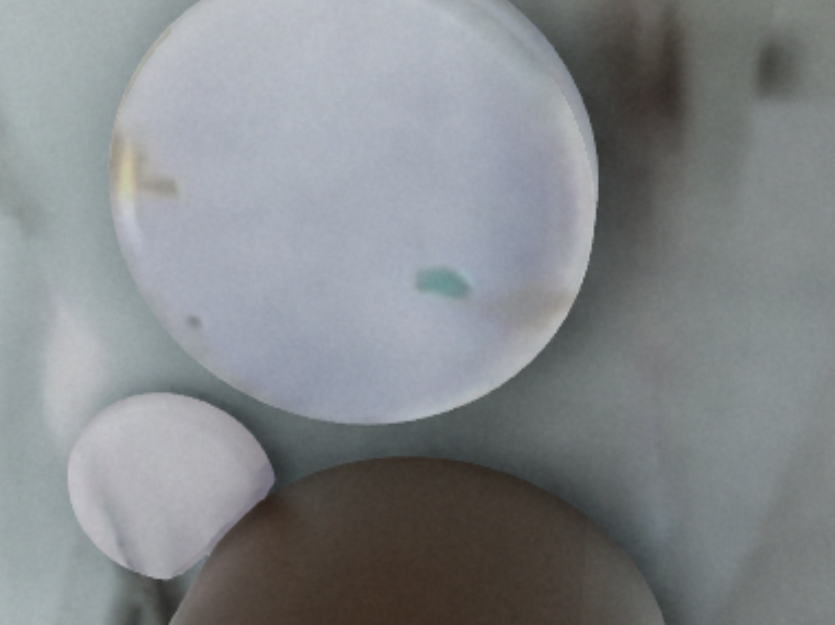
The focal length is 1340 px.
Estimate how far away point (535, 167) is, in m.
0.182
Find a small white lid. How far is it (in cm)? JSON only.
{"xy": [174, 455], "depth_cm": 21.3}
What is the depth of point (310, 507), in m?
0.206
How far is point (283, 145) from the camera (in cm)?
18.2
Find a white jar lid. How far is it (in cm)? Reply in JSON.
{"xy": [318, 117], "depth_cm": 18.1}
